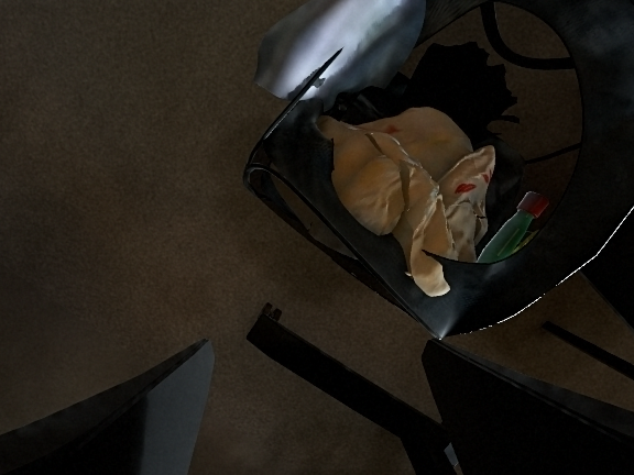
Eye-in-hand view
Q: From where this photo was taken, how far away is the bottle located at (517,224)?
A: Around 52.8 centimeters.
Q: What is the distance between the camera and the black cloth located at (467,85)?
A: Around 53.6 centimeters.
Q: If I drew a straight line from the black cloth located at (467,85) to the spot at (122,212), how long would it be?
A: Around 82.8 centimeters.
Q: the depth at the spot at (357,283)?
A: Around 93.6 centimeters.
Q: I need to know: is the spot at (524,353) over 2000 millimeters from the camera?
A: No.
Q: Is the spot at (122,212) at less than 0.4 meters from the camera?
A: No.
